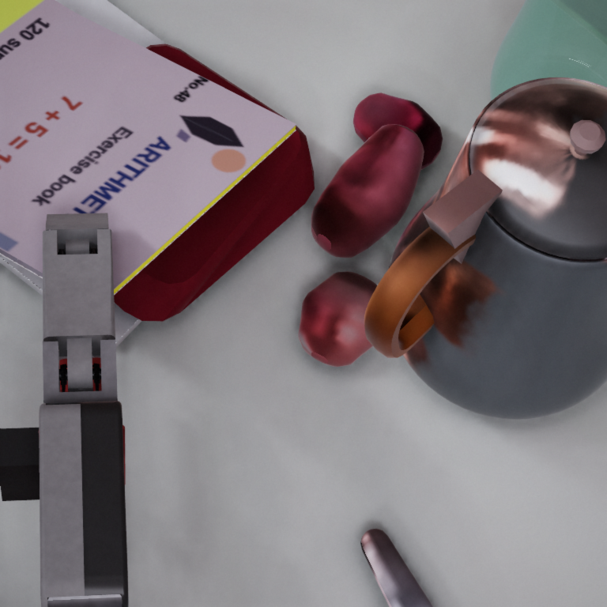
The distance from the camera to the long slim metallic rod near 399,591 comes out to 1104 mm.
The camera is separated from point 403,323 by 1127 mm.
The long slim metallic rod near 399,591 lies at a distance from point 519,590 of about 81 mm.
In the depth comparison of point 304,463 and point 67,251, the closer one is point 67,251.
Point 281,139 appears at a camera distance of 1139 mm.
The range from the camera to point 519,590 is 1136 mm.
